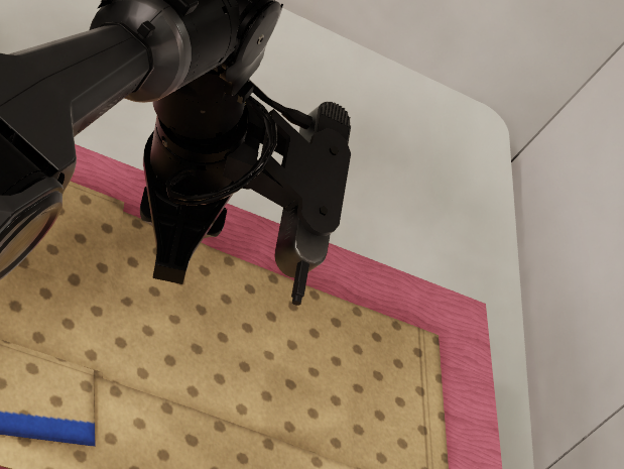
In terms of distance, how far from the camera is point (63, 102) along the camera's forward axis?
0.71 meters

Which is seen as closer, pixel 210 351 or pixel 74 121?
pixel 74 121

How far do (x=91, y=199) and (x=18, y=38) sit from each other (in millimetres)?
282

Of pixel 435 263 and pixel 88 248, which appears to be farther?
pixel 435 263

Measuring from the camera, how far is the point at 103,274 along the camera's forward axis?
1.05m

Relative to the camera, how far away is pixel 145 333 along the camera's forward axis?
40.90 inches

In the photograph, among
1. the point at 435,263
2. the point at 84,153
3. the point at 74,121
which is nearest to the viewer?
the point at 74,121

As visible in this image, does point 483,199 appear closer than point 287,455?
No

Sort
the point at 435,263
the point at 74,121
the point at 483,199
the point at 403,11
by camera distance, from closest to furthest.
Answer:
the point at 74,121 < the point at 435,263 < the point at 483,199 < the point at 403,11

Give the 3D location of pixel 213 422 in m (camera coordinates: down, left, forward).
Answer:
(0.121, 0.064, 1.016)

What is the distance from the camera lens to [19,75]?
0.71m

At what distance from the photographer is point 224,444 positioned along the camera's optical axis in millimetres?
1009

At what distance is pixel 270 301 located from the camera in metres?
1.12

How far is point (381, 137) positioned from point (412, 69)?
0.20 metres

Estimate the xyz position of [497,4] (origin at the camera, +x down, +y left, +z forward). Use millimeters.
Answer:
(-231, -186, 1581)

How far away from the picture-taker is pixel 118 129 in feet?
4.28

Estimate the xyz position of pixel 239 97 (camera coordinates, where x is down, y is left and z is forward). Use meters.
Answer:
(-0.081, 0.043, 0.935)

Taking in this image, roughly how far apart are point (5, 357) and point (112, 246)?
0.453 ft

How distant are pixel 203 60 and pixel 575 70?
818 mm

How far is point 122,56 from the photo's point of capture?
30.40 inches

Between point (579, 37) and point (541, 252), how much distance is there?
0.725ft

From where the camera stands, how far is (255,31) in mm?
874

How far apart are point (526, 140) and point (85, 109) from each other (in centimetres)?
97.2
